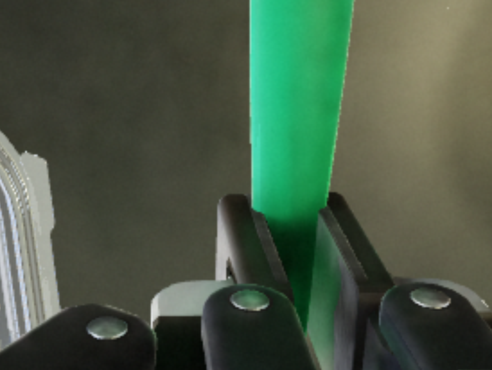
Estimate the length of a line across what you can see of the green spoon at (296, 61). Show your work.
Actual size ~ 1.5 cm
Edge pixels: (249, 58), (346, 65)
Apparent size = sqrt((346 - 249)**2 + (65 - 58)**2) = 97 px
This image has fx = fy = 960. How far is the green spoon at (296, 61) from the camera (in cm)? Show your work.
Distance from the camera = focal length * actual size / apparent size = 960 * 1.5 / 97 = 14.8 cm
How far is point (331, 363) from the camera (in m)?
0.144
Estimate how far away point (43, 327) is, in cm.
11.4
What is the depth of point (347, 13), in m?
0.149
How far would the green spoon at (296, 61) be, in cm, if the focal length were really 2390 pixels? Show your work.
Distance from the camera = focal length * actual size / apparent size = 2390 * 1.5 / 97 = 37.0 cm
